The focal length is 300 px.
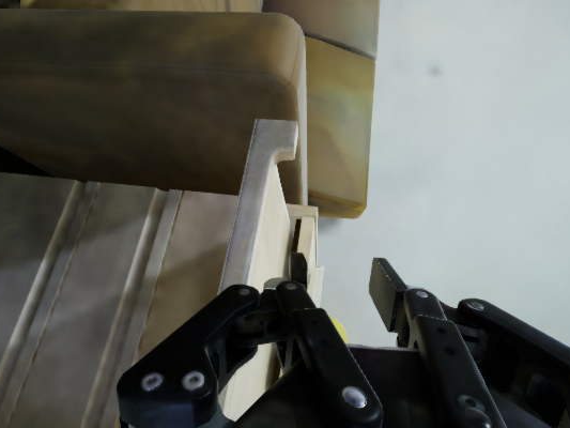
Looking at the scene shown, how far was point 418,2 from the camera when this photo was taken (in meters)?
1.53

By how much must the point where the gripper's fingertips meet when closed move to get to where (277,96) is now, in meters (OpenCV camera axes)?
(-0.037, -0.166, 0.178)

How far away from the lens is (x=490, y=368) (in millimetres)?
115

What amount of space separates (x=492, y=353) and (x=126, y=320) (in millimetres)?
421

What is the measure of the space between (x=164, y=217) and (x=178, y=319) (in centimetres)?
14.6

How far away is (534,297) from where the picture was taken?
1040 millimetres

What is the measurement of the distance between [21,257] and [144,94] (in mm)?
311

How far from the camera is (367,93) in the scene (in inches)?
41.22

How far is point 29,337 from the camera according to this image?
1.298ft

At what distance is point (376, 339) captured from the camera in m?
1.04

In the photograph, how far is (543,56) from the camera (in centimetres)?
135.7

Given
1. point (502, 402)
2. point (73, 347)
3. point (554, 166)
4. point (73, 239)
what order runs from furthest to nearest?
point (554, 166), point (73, 239), point (73, 347), point (502, 402)

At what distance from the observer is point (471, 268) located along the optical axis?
109.0cm

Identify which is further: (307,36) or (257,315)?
(307,36)

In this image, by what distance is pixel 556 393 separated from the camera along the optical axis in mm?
98

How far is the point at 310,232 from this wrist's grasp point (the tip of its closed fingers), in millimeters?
259

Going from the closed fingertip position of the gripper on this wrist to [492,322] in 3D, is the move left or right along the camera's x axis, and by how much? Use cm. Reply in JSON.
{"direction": "right", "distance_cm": 4.3}

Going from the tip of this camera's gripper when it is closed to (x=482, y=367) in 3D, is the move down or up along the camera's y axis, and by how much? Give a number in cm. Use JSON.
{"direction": "down", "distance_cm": 2.7}

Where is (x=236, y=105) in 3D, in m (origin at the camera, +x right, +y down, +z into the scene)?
(-0.061, -0.135, 0.372)

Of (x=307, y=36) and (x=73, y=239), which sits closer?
(x=73, y=239)

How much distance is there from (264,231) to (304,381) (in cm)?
18.9

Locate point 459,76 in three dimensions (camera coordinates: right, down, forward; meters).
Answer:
(0.775, -0.614, 1.363)

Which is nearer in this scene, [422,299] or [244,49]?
[422,299]

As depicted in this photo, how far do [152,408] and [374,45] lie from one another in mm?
1297

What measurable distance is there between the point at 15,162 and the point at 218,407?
0.89 m

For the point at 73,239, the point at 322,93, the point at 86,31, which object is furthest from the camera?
the point at 322,93

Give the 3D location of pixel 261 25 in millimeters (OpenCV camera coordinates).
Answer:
(-28, -215, 341)
